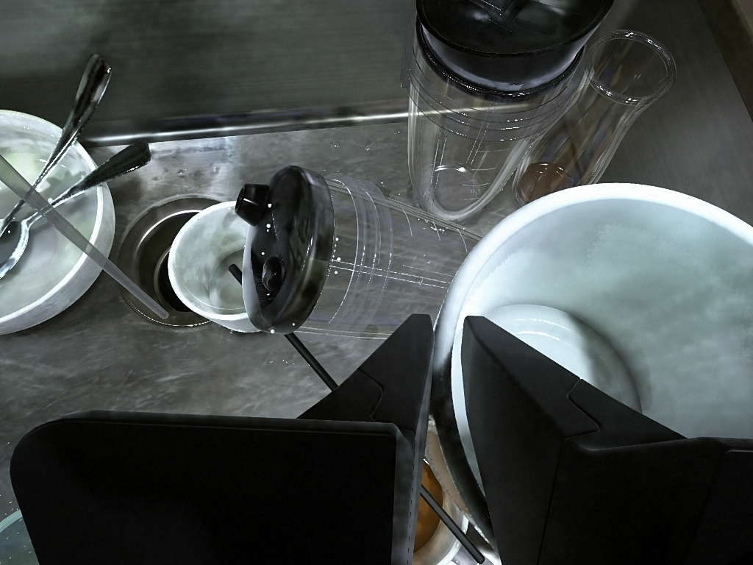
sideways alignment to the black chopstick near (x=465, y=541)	Right by 1.2 inches
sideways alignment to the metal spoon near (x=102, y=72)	Left by 8.5 inches
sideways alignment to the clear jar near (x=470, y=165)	Right by 1.4 inches
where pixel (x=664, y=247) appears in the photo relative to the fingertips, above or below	Above
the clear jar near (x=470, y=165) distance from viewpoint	12.5 inches
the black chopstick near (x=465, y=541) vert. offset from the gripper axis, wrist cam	Down by 7.6 inches
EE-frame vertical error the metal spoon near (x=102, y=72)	Up by 2.1 inches
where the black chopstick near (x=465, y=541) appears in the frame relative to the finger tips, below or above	Below
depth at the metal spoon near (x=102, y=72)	13.5 inches
